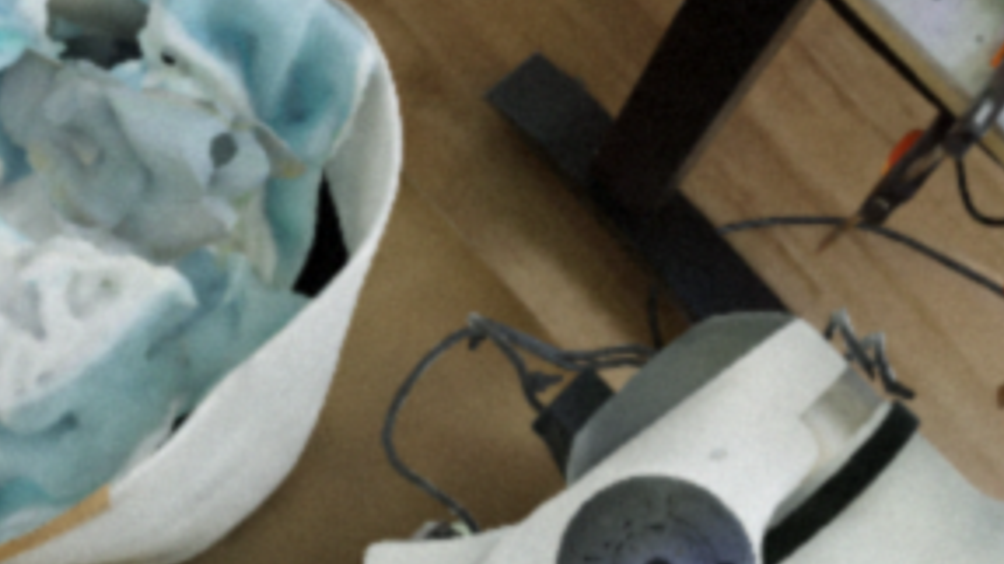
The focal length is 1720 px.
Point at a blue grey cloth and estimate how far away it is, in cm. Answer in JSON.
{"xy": [82, 145], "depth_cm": 105.4}
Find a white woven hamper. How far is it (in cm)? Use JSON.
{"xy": [162, 520], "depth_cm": 112.9}
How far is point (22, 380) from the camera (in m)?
1.039
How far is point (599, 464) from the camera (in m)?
0.655
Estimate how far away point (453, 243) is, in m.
1.404
